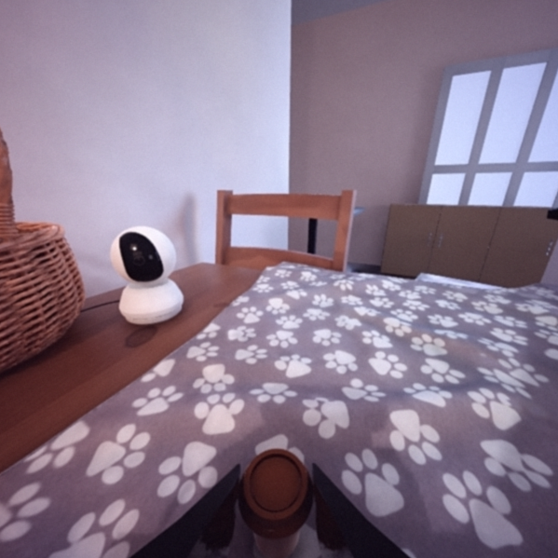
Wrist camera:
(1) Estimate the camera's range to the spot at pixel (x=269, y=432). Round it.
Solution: around 15 cm
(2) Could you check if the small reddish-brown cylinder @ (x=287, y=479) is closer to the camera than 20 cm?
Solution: yes
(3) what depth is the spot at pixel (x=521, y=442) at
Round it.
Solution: around 14 cm
